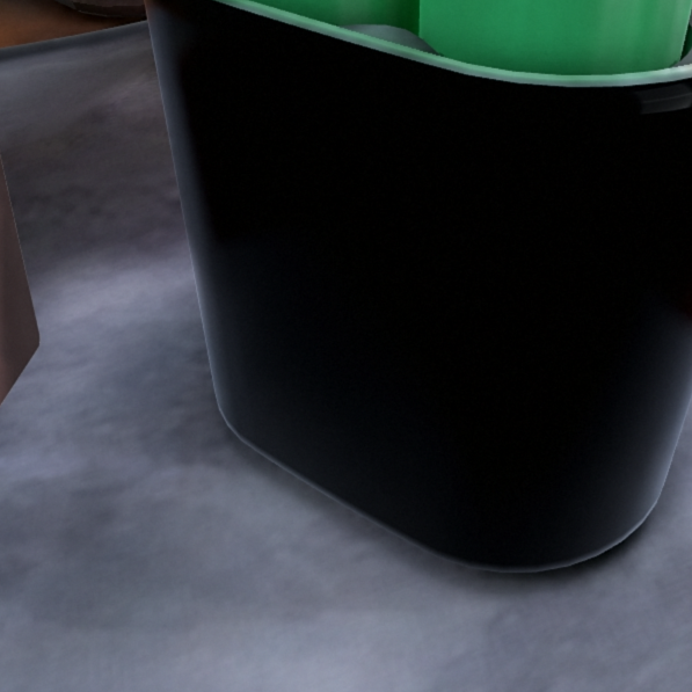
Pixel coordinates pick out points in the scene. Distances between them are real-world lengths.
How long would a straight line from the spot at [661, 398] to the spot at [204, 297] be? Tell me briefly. It comes to 1.6 in.
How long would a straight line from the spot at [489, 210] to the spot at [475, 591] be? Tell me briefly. It comes to 1.7 in.
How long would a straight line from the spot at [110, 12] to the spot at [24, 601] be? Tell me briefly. It comes to 5.7 in.
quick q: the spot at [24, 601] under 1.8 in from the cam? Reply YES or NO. NO
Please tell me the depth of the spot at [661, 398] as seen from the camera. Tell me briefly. Maybe 2.7 in.
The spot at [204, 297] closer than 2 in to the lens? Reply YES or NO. NO
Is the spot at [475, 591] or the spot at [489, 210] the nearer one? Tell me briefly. That would be the spot at [489, 210].
